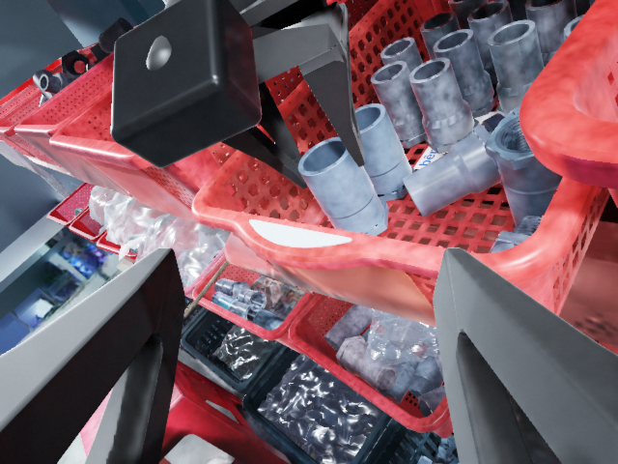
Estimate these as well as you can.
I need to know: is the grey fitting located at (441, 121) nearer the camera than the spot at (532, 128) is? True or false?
false

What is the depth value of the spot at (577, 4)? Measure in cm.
30.3

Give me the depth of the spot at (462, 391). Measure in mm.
74

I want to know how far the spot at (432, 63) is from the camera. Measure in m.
0.300

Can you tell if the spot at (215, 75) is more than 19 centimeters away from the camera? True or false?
false

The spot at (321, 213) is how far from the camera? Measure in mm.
338

